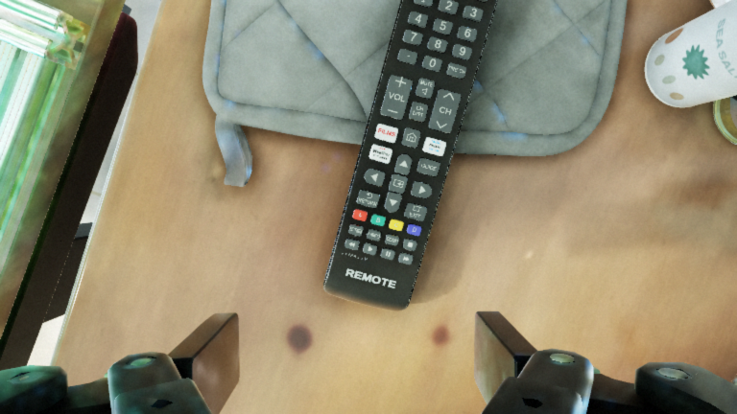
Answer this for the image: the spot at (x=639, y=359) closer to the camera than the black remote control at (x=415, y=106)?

no

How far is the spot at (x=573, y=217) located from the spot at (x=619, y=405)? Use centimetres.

It comes to 17 centimetres.

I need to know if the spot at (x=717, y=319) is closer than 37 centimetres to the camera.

yes

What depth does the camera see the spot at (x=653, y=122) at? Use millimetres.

Roughly 242 millimetres from the viewpoint.

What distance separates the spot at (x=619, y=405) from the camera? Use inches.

Approximately 3 inches.

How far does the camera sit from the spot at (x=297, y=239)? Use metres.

The depth is 0.25 metres.

